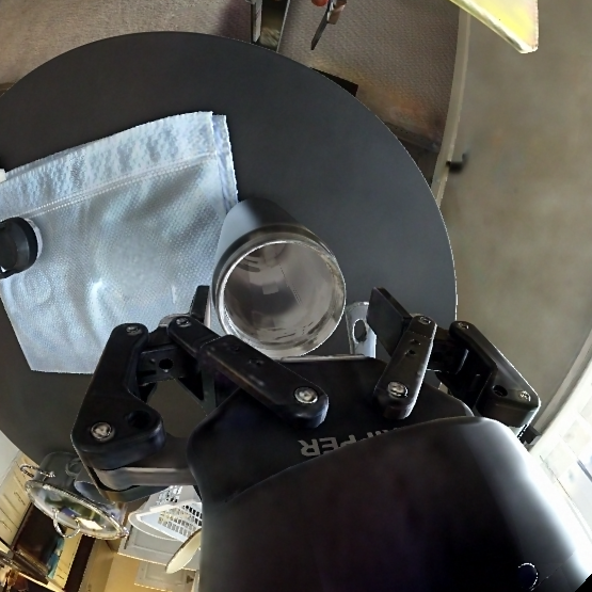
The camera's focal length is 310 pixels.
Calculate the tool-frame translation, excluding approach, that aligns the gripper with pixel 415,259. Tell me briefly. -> The gripper should go 21.3 cm right and 4.7 cm down.
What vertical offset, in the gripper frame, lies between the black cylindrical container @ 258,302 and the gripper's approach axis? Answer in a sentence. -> To bring the jaws onto the black cylindrical container @ 258,302 vertically in the wrist view, the gripper should travel 4.7 cm down.
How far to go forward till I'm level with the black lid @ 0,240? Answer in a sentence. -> The axial distance from the jaws to the black lid @ 0,240 is 16.9 cm.
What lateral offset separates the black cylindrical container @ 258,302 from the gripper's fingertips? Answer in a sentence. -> Centering the tool tip on the black cylindrical container @ 258,302 calls for a sideways translation of 1.2 cm left.
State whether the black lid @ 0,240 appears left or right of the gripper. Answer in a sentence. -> With the gripper as reference, the black lid @ 0,240 sits to the left.
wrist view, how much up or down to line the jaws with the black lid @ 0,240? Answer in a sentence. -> Aligning the fingers with the black lid @ 0,240, as seen in the wrist camera, takes a vertical move of 0.4 cm up.
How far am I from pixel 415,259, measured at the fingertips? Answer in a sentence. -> From the end effector fingertips to pixel 415,259 it is 29.6 cm.
